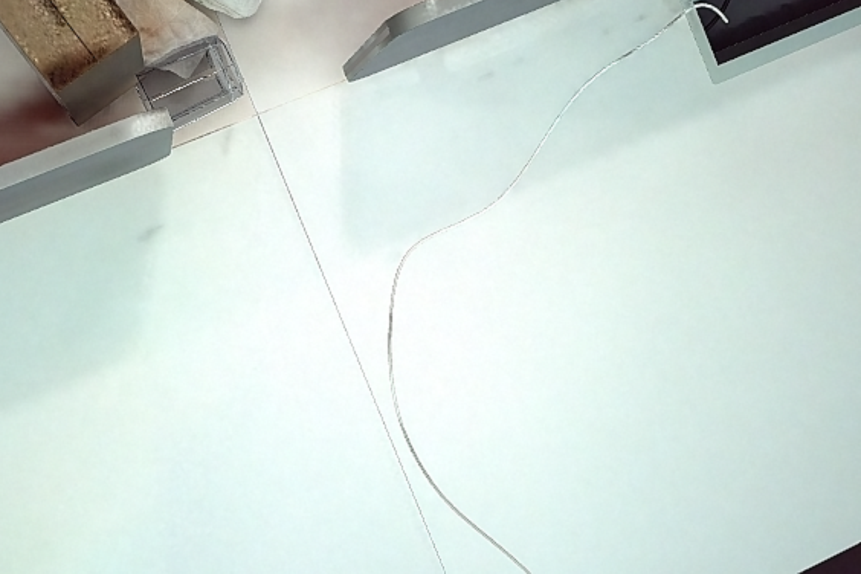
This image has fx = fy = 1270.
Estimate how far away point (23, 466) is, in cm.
131.3
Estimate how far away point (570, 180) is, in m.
1.43
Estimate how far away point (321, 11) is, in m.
1.38
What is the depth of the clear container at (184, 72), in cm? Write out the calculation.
Real span ~ 7.6 cm
Opposite edges: (173, 49), (205, 115)
Span in pixels = sqrt((205 - 173)**2 + (115 - 49)**2) = 73 px
Distance = focal length * real span / span in pixels = 1270 * 7.6 / 73 = 132.2 cm
